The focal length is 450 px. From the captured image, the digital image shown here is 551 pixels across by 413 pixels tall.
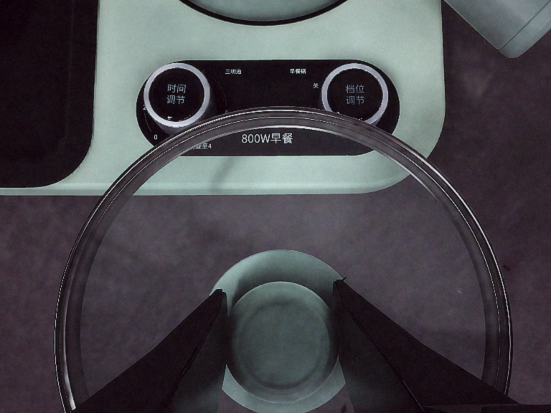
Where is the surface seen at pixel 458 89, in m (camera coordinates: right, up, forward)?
(0.119, 0.076, 0.294)

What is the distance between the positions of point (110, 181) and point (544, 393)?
281 mm

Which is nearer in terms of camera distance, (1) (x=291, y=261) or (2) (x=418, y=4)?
(1) (x=291, y=261)

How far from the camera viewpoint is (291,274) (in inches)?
5.45

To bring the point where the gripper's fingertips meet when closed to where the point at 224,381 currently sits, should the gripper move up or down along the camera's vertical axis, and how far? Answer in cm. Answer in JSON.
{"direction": "down", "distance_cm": 2.4}

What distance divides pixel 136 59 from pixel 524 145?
241 mm

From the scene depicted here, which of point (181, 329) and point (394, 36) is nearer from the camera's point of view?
point (181, 329)

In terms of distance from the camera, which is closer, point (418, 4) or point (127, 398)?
point (127, 398)

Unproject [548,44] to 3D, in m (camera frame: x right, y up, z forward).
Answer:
(0.179, 0.106, 0.296)

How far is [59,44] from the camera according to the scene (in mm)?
250

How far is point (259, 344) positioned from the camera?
0.113m

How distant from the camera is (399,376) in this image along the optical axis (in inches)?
3.19

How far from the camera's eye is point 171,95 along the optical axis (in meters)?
0.215

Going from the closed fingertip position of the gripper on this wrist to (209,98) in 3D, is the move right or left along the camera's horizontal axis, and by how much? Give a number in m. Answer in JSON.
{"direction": "left", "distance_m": 0.032}

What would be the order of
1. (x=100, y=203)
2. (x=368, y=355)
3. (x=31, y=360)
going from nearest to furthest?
(x=368, y=355) < (x=100, y=203) < (x=31, y=360)

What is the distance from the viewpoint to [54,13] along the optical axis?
252mm

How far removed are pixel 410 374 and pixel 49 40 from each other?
0.840ft

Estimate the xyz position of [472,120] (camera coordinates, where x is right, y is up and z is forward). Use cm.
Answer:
(12.7, 5.6, 29.2)

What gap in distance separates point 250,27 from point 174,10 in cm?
4.2

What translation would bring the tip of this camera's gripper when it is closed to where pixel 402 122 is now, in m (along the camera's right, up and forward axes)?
(0.065, 0.072, 0.103)

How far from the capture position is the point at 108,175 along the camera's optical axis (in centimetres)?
23.3

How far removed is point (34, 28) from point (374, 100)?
0.190 m

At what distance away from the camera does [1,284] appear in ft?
0.934

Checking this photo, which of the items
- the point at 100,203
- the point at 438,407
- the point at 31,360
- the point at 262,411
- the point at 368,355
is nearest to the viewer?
the point at 438,407

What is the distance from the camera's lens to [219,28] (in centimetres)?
24.1

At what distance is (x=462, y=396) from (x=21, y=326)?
11.16 inches

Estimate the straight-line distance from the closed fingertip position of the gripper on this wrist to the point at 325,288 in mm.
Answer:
16
